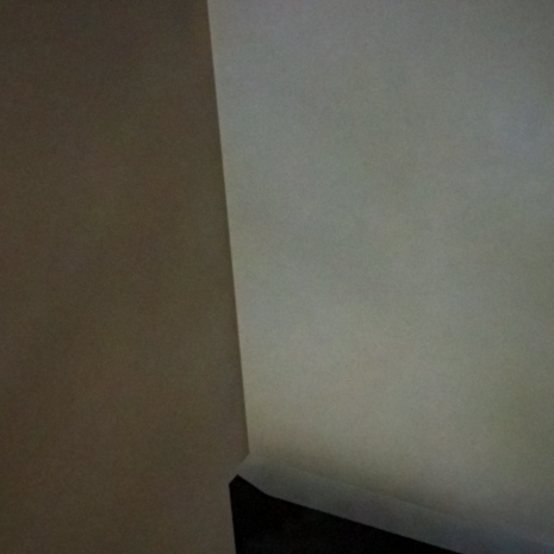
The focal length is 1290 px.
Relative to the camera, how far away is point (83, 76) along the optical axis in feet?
2.595

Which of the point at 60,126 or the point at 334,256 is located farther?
the point at 334,256

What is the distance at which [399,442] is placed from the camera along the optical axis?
0.992 meters

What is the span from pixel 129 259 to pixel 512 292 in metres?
0.262

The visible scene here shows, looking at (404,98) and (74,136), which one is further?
(404,98)

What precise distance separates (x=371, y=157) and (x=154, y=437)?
26.0 centimetres

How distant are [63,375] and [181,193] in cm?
16.5

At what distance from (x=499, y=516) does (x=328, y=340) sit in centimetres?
18.6

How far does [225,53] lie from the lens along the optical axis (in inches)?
35.78

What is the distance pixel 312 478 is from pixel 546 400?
231mm

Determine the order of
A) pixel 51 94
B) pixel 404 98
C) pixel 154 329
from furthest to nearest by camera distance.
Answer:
pixel 154 329 → pixel 404 98 → pixel 51 94

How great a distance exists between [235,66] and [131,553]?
0.363 metres

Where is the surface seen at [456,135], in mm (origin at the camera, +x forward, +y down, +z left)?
(843, -93, -118)

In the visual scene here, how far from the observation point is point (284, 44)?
88.0 cm

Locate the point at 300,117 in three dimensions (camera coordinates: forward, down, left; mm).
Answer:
(901, -112, -17)

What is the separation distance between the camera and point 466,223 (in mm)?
871

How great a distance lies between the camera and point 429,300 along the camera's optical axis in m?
0.916

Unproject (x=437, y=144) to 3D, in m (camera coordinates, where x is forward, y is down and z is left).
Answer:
(0.854, -0.088, -0.107)

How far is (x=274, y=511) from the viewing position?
1.042 m

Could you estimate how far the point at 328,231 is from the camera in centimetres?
93.5

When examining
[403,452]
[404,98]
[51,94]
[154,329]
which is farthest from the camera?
[403,452]

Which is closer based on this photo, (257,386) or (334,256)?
(334,256)

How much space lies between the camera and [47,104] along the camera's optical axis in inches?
30.11
